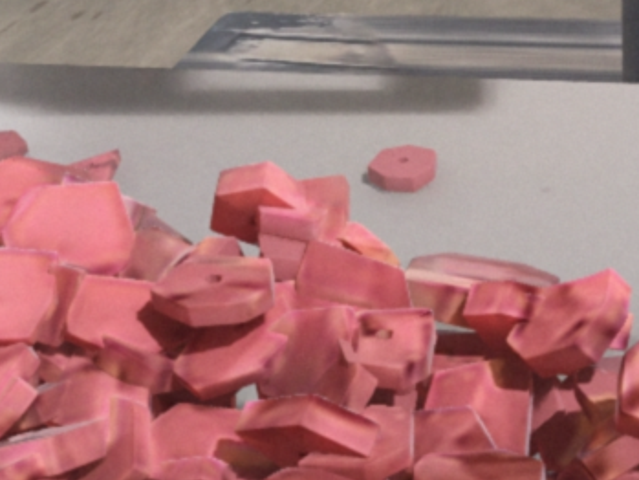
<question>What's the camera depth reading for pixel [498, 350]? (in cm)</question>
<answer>17.8 centimeters.</answer>
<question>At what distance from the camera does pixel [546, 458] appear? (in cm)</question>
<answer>17.5 centimeters.</answer>
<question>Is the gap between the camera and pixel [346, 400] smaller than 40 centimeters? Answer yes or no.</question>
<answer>Yes.</answer>
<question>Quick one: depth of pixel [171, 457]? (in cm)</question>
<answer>17.3 centimeters.</answer>
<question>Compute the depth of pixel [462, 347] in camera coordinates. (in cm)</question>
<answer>18.2 centimeters.</answer>
